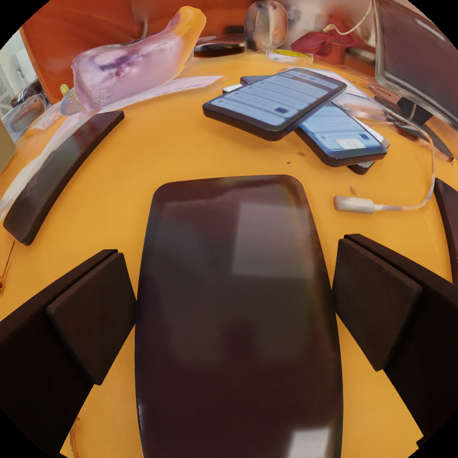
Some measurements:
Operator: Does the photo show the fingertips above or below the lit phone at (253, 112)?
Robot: below
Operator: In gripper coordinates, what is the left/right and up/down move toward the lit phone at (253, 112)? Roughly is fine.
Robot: 2 cm to the right / 8 cm up
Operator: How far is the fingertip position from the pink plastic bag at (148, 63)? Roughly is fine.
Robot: 26 cm
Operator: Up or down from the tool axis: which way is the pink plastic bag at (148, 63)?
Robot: up
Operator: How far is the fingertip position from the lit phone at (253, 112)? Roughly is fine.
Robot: 11 cm
